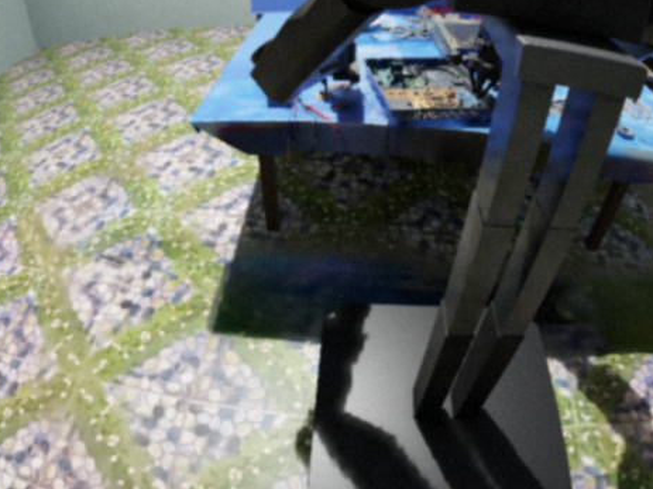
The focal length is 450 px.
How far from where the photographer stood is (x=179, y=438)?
1.14m

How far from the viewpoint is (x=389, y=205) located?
6.137ft

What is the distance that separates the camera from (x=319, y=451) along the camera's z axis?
0.91m

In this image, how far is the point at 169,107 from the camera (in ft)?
8.12

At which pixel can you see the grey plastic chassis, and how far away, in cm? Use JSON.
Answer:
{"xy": [449, 75], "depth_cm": 126.0}

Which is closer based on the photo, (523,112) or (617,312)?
(523,112)

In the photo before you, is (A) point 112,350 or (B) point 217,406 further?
(A) point 112,350

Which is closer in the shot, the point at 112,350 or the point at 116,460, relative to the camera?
the point at 116,460

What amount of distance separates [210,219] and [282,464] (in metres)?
1.04

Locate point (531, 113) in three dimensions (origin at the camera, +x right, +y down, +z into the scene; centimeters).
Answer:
(22.2, -14.2, 43.5)

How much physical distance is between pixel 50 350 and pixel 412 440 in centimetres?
121.5

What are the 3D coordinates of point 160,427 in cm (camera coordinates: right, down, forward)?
(-48.4, 53.6, 116.3)

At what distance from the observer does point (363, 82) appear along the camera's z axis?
122.7cm

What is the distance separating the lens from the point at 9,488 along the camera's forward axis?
3.131ft

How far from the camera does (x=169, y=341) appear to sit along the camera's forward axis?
4.503ft

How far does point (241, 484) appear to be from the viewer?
1065mm

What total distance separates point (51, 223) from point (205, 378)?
110.7 centimetres

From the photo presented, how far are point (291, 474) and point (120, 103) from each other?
243.0 centimetres
